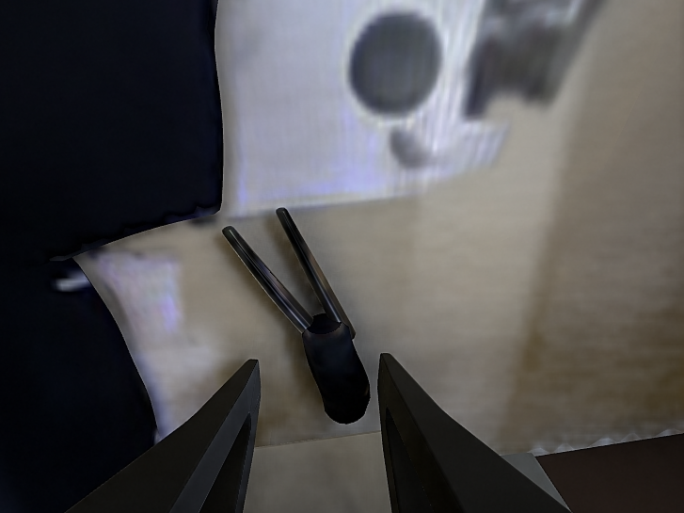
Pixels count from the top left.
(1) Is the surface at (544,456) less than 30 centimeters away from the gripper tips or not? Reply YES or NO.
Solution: YES
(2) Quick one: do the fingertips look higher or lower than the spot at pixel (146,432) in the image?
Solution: higher
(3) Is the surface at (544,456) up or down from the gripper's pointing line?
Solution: down
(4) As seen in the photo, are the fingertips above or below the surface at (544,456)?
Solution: above
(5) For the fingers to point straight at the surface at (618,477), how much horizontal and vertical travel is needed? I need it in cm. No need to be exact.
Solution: 13 centimeters right / 7 centimeters down
